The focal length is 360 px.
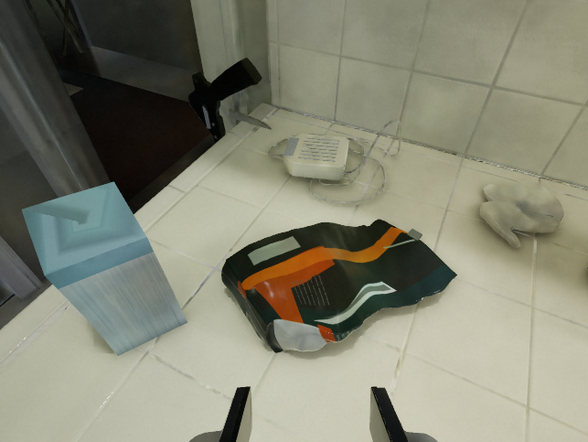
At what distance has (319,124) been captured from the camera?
627 mm

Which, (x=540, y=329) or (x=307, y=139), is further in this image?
(x=307, y=139)

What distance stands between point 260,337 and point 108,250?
16.4cm

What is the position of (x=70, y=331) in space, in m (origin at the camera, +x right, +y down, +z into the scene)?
(-0.222, 0.110, 0.360)

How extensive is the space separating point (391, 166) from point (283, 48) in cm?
26.3

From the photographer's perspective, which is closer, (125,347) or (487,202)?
(125,347)

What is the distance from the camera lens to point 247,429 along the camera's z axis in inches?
5.91

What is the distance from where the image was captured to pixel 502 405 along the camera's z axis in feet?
1.02

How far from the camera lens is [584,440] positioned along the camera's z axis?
292 millimetres

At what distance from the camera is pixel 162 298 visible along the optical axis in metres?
0.32

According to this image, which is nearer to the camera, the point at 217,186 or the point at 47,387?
the point at 47,387

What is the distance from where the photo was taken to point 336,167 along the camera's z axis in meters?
0.49

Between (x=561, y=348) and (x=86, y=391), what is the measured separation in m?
0.45

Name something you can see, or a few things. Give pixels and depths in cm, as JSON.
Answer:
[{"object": "light blue box", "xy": [97, 274], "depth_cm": 26.7}, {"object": "green coffee packet", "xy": [334, 291], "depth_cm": 33.1}]

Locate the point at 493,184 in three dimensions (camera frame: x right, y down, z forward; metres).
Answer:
(0.289, -0.053, 0.518)

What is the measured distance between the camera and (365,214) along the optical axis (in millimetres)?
475

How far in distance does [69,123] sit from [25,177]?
0.25 metres

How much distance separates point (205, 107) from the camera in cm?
61.6
